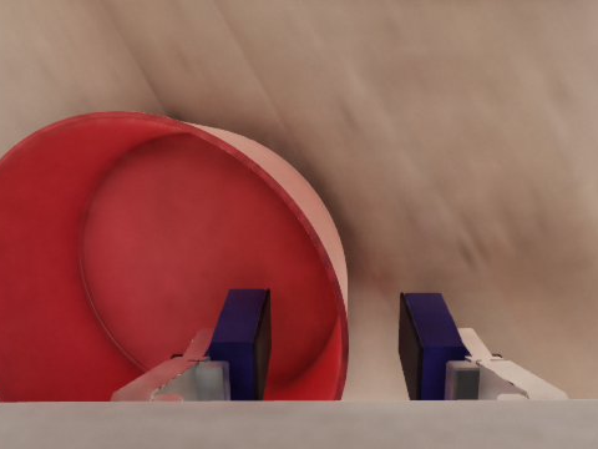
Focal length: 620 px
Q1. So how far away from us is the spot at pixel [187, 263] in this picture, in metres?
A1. 0.214 m.

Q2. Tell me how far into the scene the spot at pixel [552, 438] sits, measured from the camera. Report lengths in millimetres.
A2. 91 mm.

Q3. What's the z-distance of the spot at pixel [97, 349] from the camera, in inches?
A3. 8.8 in.

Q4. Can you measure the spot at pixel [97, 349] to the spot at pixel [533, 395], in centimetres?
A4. 15.8 cm.

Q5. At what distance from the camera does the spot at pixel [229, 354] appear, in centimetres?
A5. 13.9 cm.

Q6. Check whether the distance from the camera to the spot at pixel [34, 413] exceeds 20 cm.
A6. Nope.

